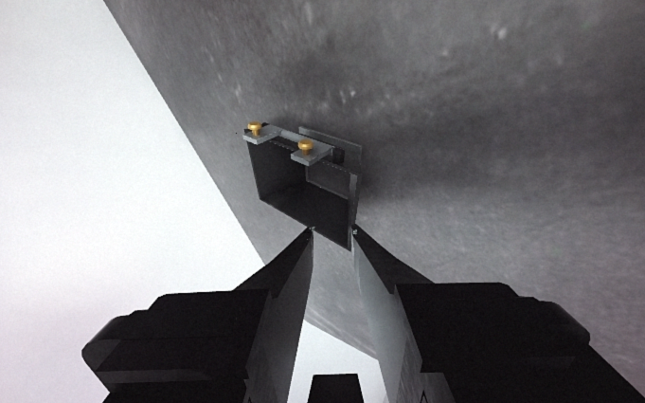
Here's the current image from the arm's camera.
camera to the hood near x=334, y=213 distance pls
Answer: It's 8.8 inches away.
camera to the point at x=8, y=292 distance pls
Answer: It's 12.0 inches away.
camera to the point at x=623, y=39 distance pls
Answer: It's 3.3 inches away.
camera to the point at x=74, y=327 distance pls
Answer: It's 13.6 inches away.
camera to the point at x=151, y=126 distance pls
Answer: It's 15.9 inches away.
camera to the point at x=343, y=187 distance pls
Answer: It's 9.1 inches away.
